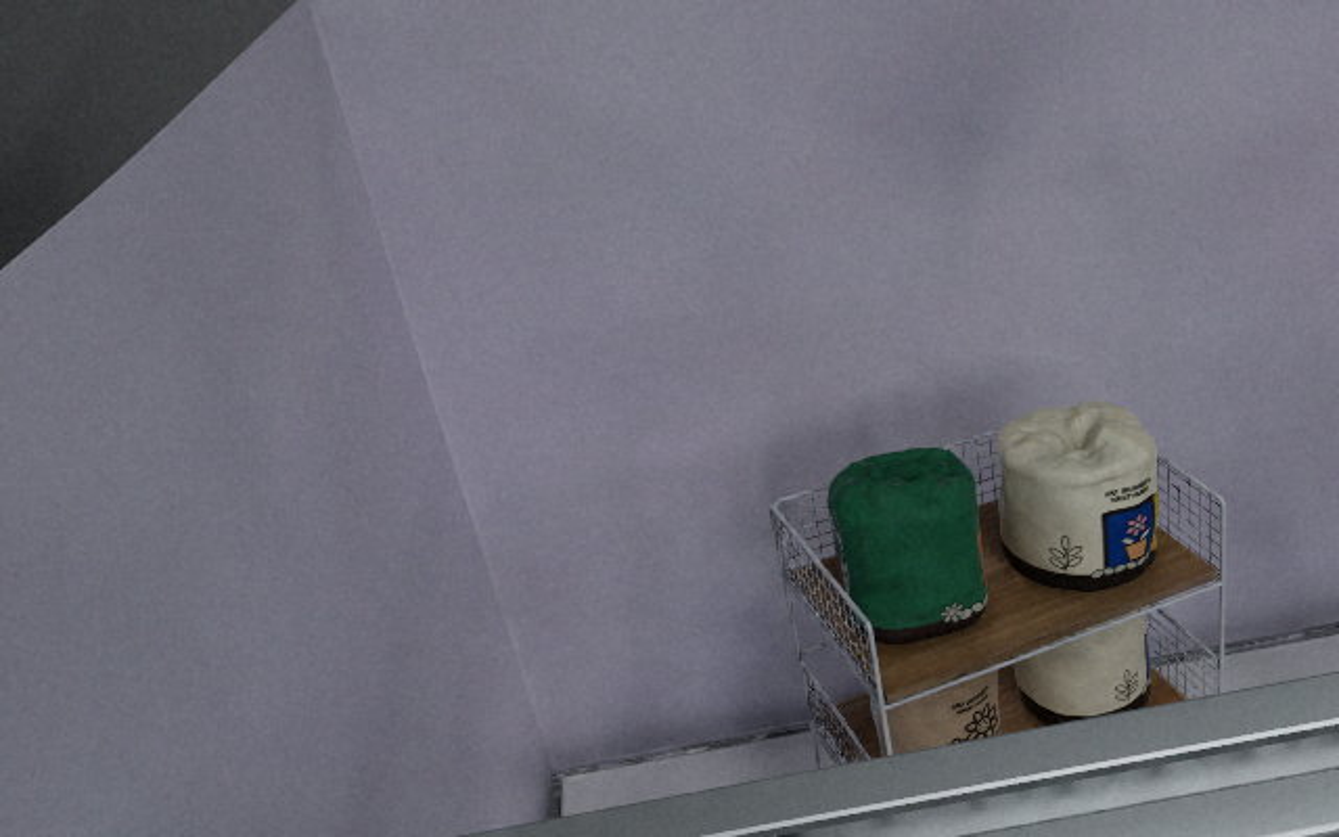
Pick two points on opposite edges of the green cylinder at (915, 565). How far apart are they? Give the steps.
Physical size ~ 14.9 cm
Endpoints: (893, 452), (930, 637)
Size in the image = sqrt((930 - 893)**2 + (637 - 452)**2) = 189 px
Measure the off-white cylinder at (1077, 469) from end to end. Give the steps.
Physical size ~ 15.1 cm
Endpoints: (1075, 403), (1081, 592)
Size in the image = sqrt((1081 - 1075)**2 + (592 - 403)**2) = 189 px
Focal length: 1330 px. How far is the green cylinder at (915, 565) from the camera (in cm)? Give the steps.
Depth = focal length * physical size / size in the image = 1330 * 14.9 / 189 = 104.9 cm
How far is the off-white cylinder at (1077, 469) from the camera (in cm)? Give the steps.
Depth = focal length * physical size / size in the image = 1330 * 15.1 / 189 = 106.3 cm
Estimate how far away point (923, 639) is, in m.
1.030
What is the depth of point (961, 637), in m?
1.033
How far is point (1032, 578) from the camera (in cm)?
107.1
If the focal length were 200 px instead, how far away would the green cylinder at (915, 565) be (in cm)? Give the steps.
Depth = focal length * physical size / size in the image = 200 * 14.9 / 189 = 15.8 cm
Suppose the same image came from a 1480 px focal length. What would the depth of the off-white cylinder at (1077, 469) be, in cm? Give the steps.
Depth = focal length * physical size / size in the image = 1480 * 15.1 / 189 = 118.2 cm
